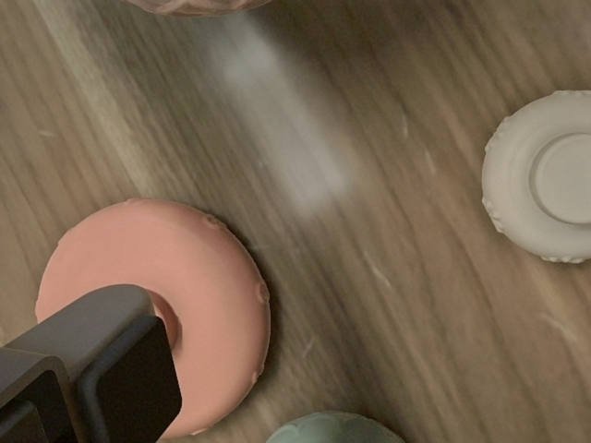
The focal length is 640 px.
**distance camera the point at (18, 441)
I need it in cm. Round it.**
9 centimeters

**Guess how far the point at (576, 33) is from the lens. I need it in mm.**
200 millimeters

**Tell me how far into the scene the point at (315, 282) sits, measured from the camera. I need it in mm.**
224 millimeters

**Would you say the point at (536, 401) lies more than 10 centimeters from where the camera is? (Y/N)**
Y

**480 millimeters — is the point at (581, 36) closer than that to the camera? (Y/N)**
Y

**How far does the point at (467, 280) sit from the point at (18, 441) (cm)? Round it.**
16 centimeters

